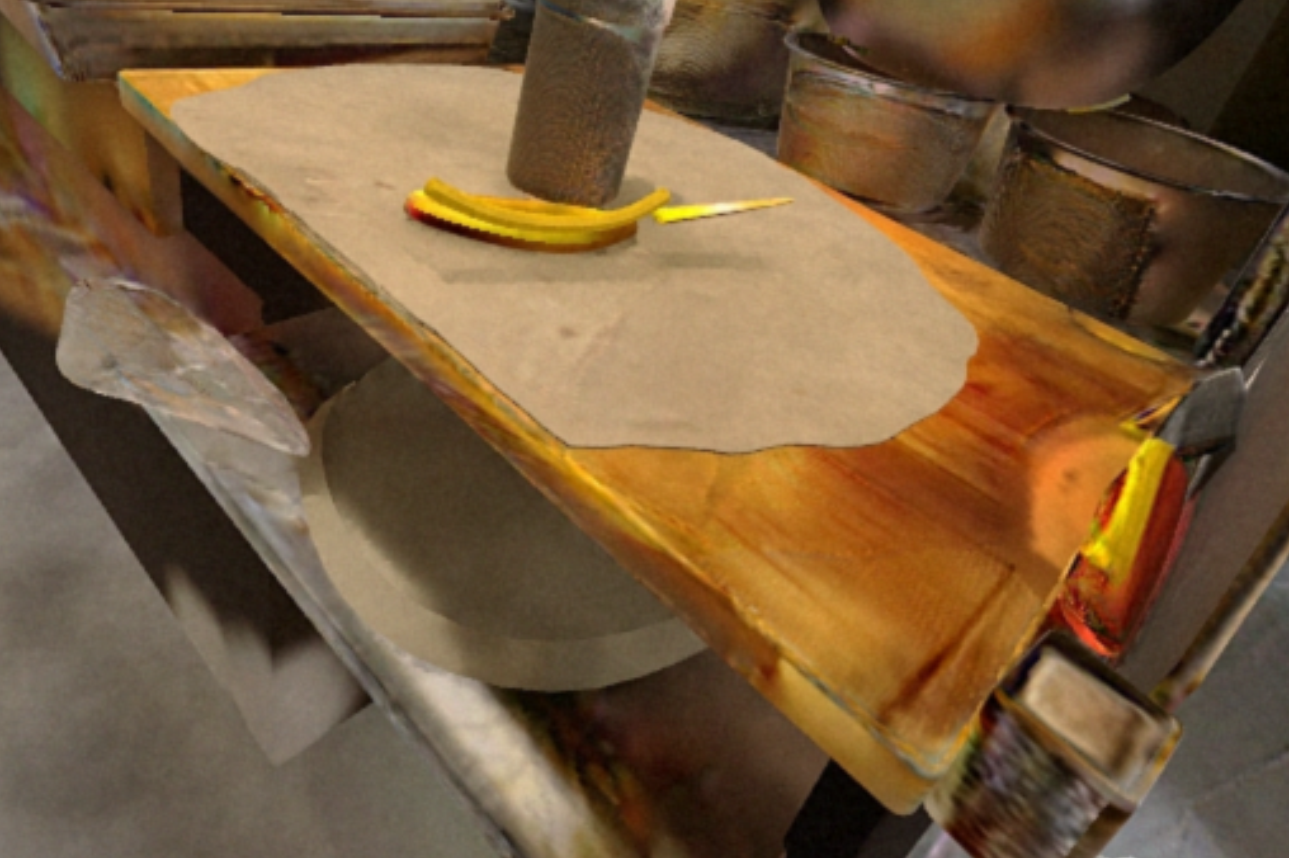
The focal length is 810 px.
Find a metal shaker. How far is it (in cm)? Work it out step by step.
Location: (612, 39)
Edge pixels: (525, 66), (647, 88)
Span in the image = √((647 − 525)² + (88 − 66)²) = 124 px
Real span ≈ 5.8 cm
Distance from the camera = focal length × real span ÷ span in the image = 810 × 5.8 ÷ 124 = 37.9 cm
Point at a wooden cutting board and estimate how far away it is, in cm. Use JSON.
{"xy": [823, 577], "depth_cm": 22.4}
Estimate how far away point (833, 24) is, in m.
0.537
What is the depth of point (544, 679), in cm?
37.6
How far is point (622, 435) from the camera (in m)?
0.257
